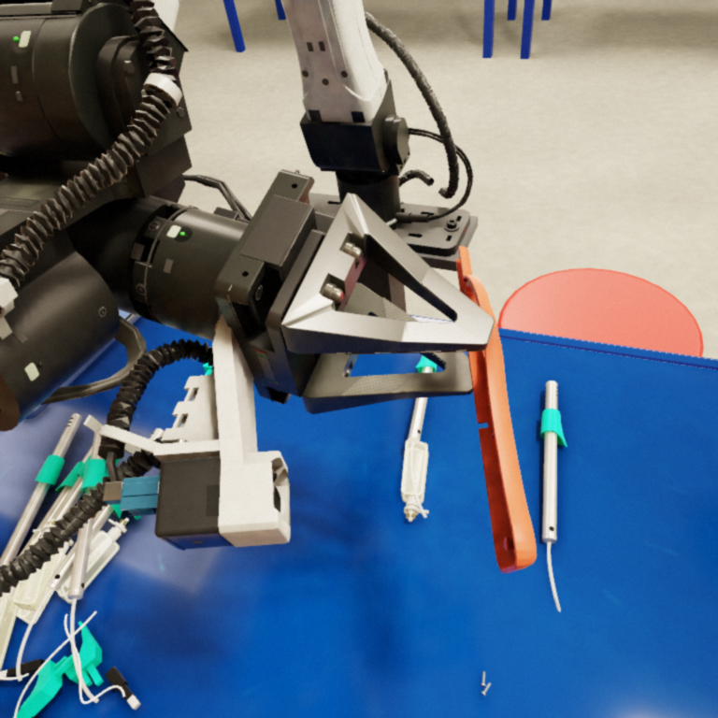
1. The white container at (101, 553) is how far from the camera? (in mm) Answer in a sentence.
The white container at (101, 553) lies at roughly 393 mm from the camera.
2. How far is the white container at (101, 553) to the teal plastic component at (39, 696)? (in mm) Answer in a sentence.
The straight-line distance between the white container at (101, 553) and the teal plastic component at (39, 696) is 87 mm.
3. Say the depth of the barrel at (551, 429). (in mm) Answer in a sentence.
The photo places the barrel at (551, 429) at a depth of 415 mm.
